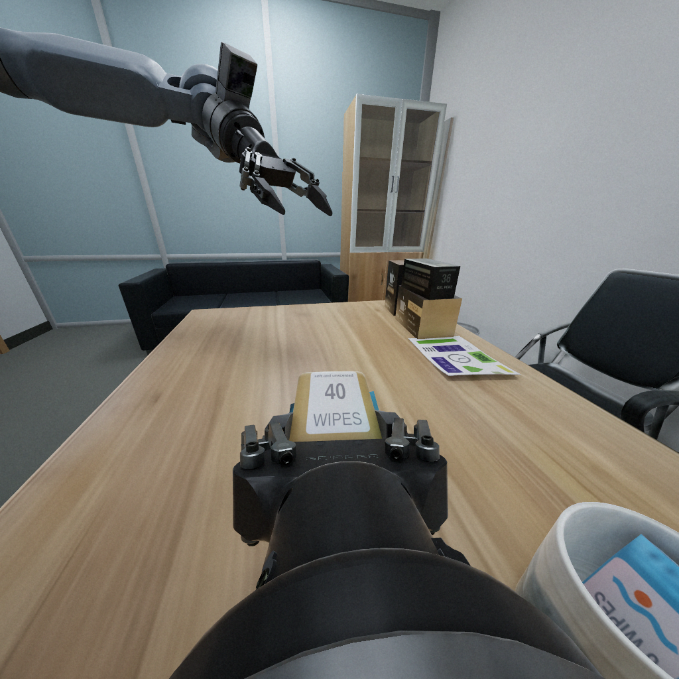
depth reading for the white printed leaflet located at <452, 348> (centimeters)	57
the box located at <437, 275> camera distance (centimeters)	55
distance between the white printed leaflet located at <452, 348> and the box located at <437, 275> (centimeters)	17
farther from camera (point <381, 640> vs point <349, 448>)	point <349, 448>
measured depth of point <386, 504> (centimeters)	6
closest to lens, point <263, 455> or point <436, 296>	point <263, 455>
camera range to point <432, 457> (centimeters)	11
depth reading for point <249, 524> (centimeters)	10
